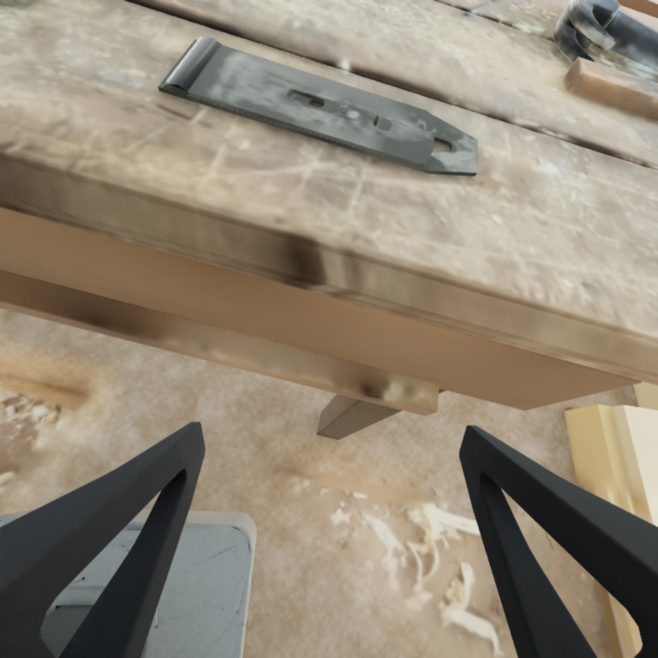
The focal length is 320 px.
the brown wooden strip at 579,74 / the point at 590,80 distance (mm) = 9
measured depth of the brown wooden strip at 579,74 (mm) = 239
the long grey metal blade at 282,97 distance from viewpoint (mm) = 179
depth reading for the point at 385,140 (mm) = 179
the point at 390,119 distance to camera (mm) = 187
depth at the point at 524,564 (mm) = 84
